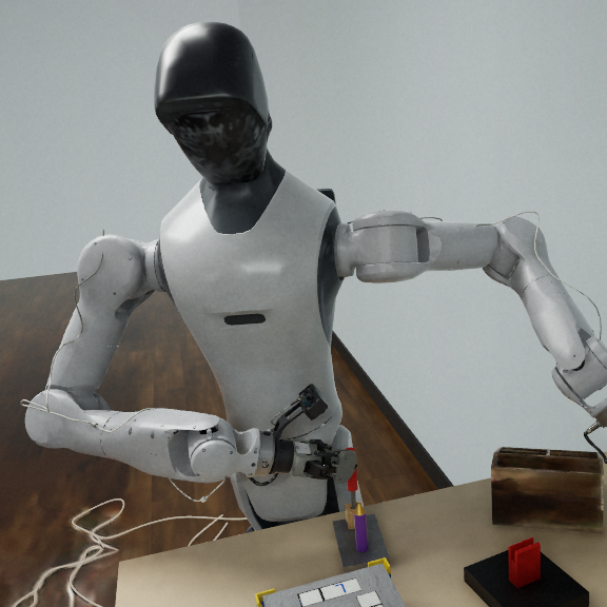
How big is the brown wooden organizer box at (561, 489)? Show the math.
Actual span ~ 19.5 cm
Endpoints: (491, 486), (603, 492)
Apparent span = sqrt((603 - 491)**2 + (492 - 486)**2) = 112 px
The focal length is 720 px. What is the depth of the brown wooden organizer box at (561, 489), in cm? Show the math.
Depth = focal length * actual span / apparent span = 720 * 19.5 / 112 = 125.4 cm
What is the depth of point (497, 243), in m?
1.38
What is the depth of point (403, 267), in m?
1.23
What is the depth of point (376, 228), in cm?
122.7
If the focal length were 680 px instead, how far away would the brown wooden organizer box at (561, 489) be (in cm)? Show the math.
Depth = focal length * actual span / apparent span = 680 * 19.5 / 112 = 118.4 cm
